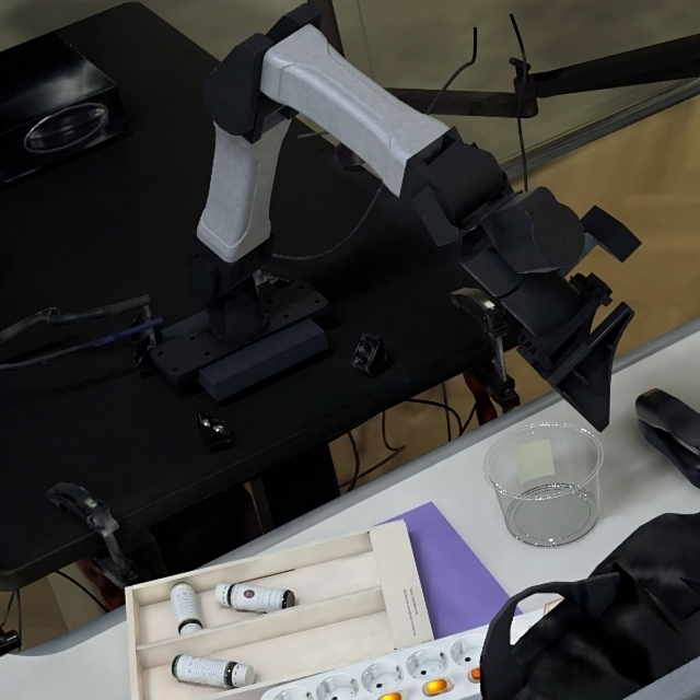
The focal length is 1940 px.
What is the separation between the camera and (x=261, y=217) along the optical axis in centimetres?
201.5

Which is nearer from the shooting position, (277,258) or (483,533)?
(483,533)

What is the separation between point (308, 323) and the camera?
7.051 ft

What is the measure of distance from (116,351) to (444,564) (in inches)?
21.33

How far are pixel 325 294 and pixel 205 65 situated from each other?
68.5 cm

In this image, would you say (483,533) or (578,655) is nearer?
(578,655)

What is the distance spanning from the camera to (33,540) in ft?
6.516

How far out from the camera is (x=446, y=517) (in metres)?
1.963

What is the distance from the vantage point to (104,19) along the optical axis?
9.916ft

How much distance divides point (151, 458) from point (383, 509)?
26.0cm

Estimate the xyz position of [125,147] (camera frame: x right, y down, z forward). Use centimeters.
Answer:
(-30.8, -27.8, 265.9)

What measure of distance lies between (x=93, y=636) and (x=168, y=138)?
3.054 feet

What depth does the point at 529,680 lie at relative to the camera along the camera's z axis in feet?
4.189

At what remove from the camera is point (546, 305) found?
1746mm

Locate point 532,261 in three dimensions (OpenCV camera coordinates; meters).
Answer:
(0.158, -0.076, 1.680)

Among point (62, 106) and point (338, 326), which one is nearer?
point (338, 326)

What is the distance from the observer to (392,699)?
1712mm
